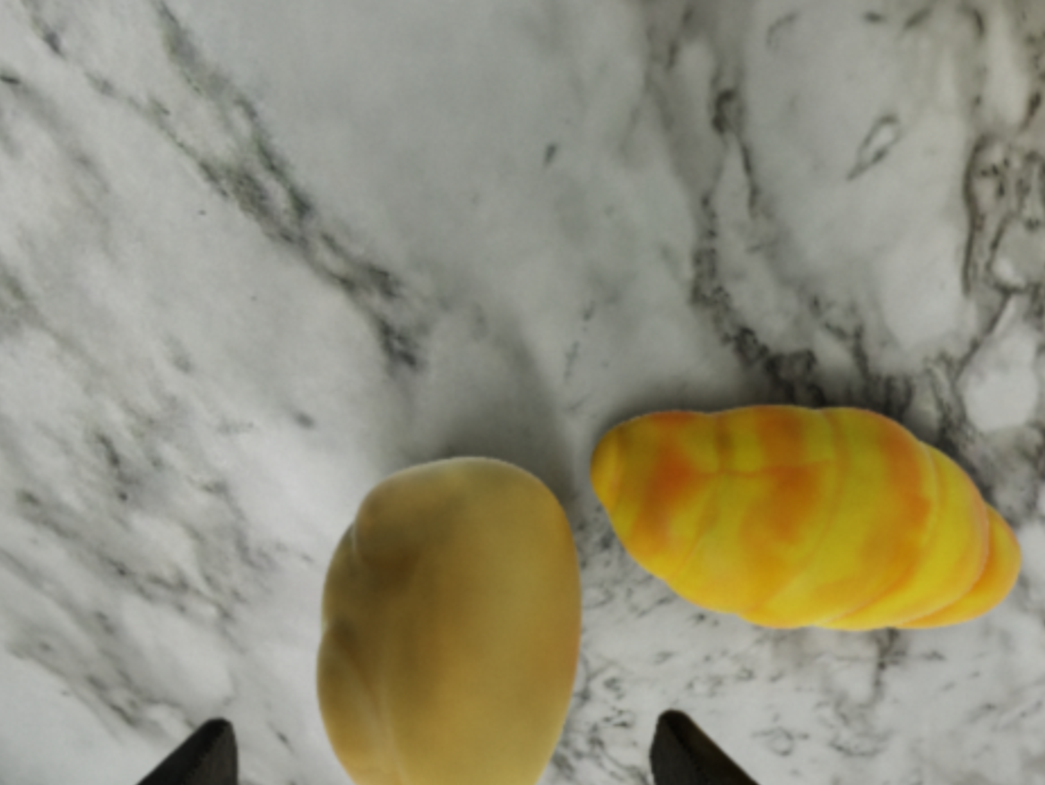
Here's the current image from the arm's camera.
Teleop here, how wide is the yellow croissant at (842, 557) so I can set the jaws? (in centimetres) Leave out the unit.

5.9

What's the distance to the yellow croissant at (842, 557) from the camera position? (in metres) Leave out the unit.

0.119

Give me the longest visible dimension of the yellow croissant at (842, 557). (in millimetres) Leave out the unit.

110

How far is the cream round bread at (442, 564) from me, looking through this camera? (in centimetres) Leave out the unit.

8.6

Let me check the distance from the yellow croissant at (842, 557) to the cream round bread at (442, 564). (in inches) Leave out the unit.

4.0

